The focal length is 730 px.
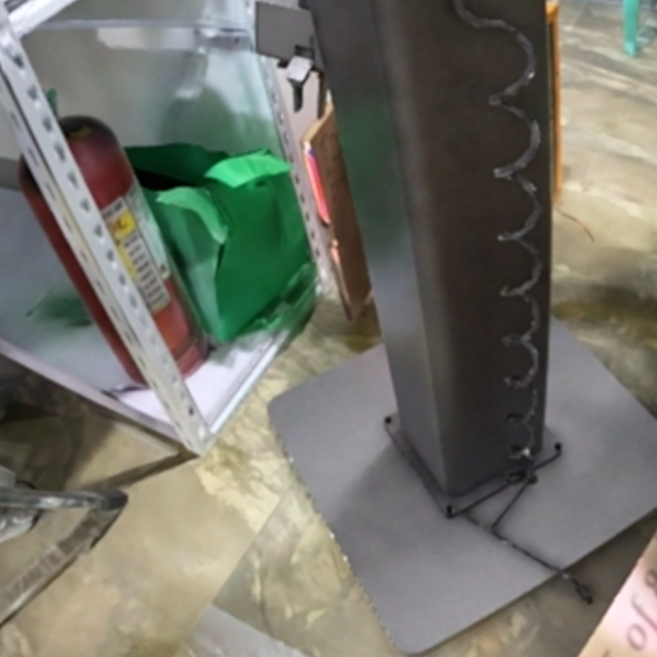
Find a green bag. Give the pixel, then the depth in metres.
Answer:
(261, 280), 1.218 metres

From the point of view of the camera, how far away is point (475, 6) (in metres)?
0.510

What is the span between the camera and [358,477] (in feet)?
3.414

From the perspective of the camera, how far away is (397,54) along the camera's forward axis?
513 mm

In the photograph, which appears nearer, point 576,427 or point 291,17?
point 291,17

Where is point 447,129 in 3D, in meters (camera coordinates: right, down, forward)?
(0.097, -0.160, 0.573)

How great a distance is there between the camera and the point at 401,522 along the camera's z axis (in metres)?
0.978

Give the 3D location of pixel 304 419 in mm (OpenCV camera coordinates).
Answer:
(-37, 141, 1130)

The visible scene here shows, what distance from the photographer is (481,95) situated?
0.566 metres

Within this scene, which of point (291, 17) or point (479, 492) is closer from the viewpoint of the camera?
point (291, 17)

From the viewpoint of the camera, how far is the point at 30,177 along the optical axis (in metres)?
0.915

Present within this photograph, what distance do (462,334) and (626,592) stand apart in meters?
0.310

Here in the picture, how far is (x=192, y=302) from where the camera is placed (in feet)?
3.996

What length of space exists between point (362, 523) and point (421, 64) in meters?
0.659

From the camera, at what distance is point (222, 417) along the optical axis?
3.862ft

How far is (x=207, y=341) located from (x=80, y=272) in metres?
0.300

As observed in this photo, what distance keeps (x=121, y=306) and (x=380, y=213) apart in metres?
0.389
